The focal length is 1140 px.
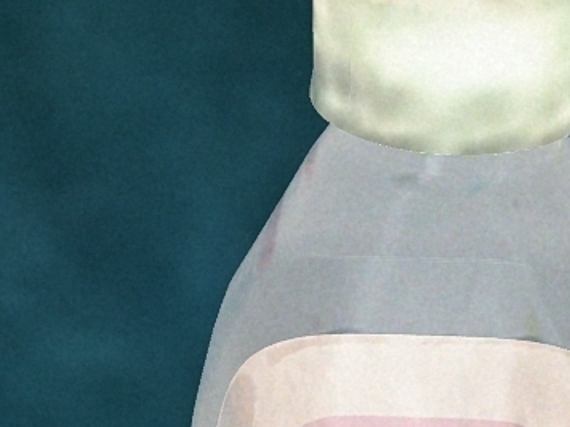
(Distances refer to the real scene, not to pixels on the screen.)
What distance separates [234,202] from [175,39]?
2.7 cm

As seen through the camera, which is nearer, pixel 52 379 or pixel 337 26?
pixel 337 26

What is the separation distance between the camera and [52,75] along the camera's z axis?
164 mm

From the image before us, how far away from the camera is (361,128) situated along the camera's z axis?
11.7cm

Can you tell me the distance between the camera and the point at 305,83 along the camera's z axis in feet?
0.529

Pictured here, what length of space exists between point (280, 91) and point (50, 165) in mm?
37

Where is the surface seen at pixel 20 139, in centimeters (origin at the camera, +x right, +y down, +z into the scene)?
(-3.9, -1.1, 16.9)

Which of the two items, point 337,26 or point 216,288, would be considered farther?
point 216,288

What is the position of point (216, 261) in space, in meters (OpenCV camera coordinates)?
(-0.010, 0.007, 0.177)

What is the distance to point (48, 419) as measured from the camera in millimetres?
195

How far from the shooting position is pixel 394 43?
11.1 cm

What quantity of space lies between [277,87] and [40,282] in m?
0.051

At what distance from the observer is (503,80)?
11.1 cm

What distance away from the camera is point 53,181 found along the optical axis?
6.78 inches

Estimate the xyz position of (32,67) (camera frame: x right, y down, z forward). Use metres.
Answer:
(-0.036, -0.021, 0.164)

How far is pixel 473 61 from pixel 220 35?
5.7 cm

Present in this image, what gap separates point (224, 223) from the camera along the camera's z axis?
6.82 inches

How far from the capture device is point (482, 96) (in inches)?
4.37

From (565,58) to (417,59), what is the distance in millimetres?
15

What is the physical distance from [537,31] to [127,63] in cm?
7.0
